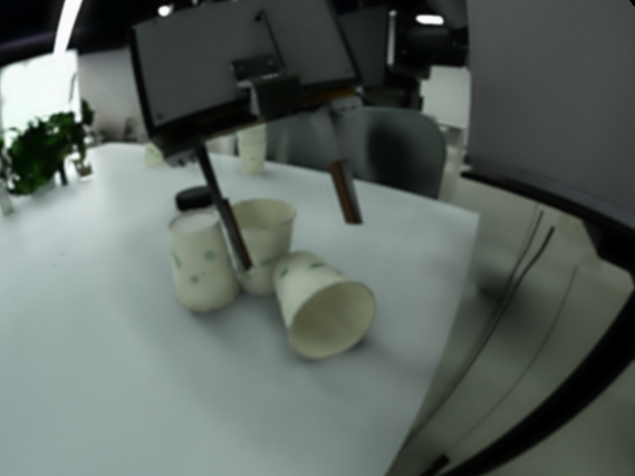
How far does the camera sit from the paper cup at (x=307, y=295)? 184 mm
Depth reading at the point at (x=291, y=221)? 254 mm
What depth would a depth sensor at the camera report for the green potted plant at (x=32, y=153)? 456 mm
